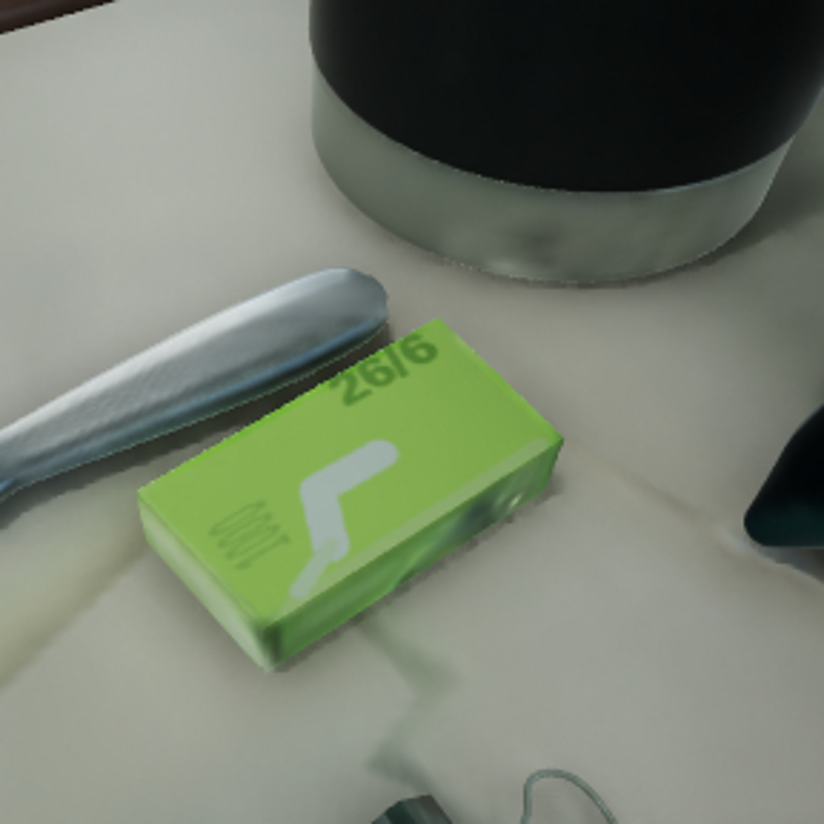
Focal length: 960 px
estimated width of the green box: 3.8cm.
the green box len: 6.8cm.
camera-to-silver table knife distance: 17.4cm.
